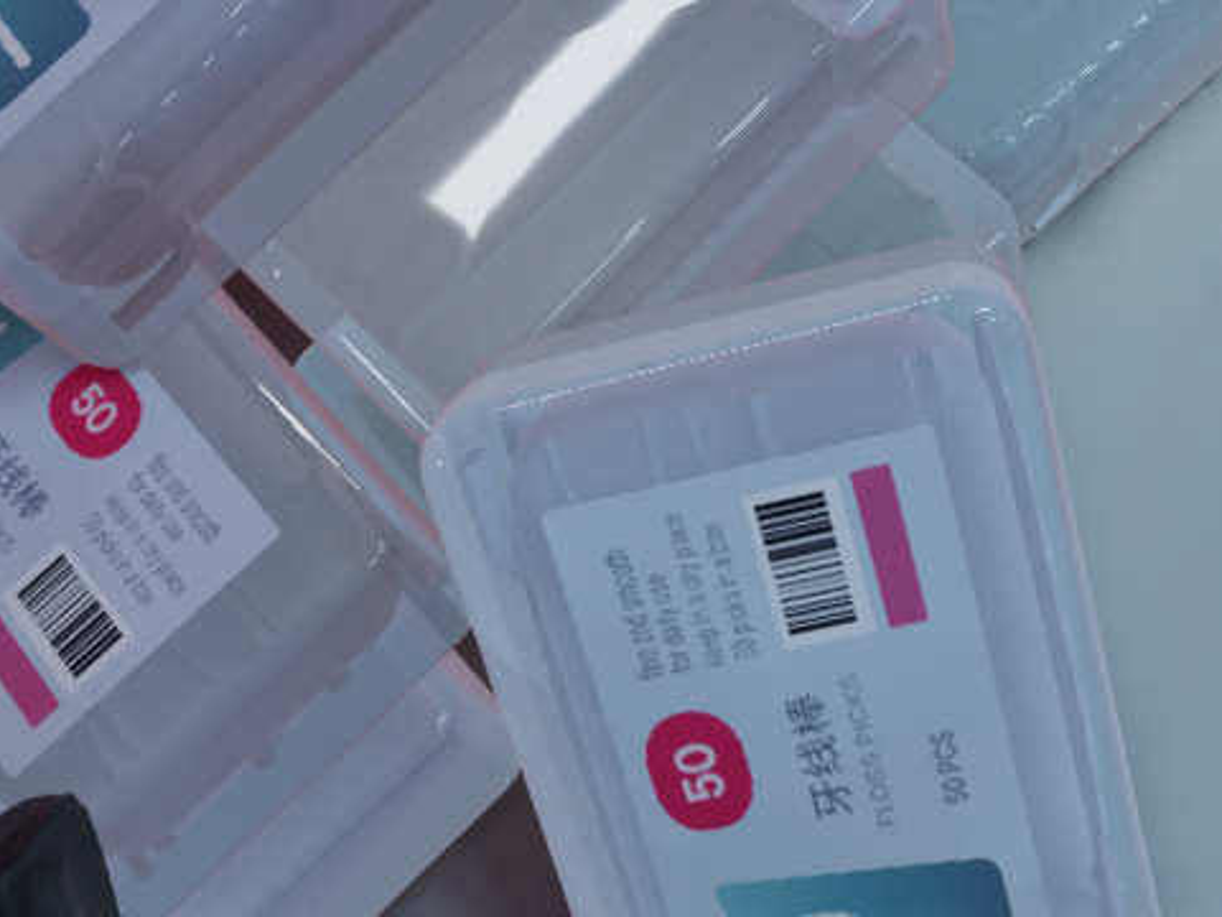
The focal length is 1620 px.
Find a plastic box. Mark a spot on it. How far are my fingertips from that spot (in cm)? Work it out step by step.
Where the fingertips would meet: at (769, 892), depth ≈ 9.8 cm
Plastic box: at (846, 467), depth ≈ 14.2 cm
Ahead = object depth - fingertip depth = 14.2 - 9.8 = 4.4 cm
Right of the fingertips ≈ 0.7 cm
Down from the fingertips ≈ -2.6 cm
Distance = √(ahead² + right² + down²) = √(4.4² + 0.7² + (-2.6)²) = 5.2 cm
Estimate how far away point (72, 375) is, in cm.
18.0
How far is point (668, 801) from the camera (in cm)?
15.4
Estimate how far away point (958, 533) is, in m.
0.143
